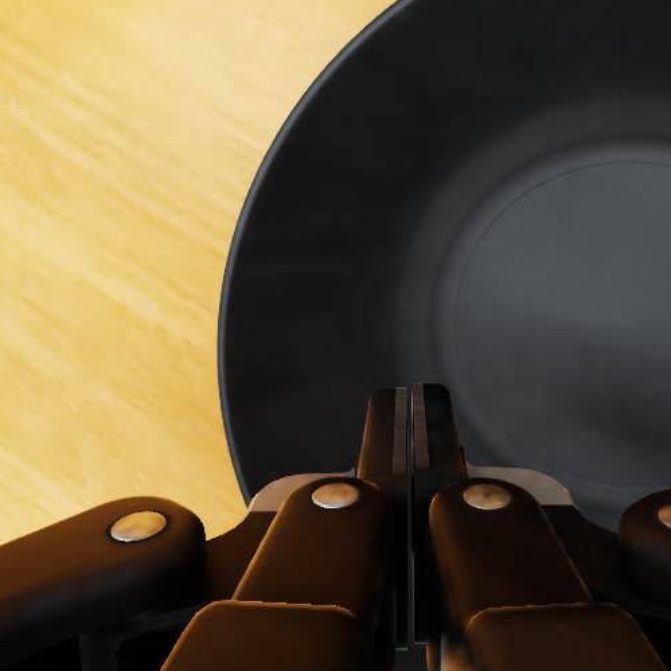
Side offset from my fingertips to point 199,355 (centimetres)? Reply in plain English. The lateral move that lines the hand up with point 199,355 is 6.9 cm to the left.
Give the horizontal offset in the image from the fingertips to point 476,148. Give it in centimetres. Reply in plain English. The lateral move that lines the hand up with point 476,148 is 1.8 cm to the right.
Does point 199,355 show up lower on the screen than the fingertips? No.
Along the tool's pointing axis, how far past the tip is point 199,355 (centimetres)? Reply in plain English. The approach depth from the fingertips to point 199,355 is about 9.7 cm.
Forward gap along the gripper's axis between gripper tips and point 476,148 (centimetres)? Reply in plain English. Looking down the gripper's axis, the fingertips are behind point 476,148 by 6.3 cm.
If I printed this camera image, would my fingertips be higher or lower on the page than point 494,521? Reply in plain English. In the camera image, the fingertips appear higher than point 494,521.
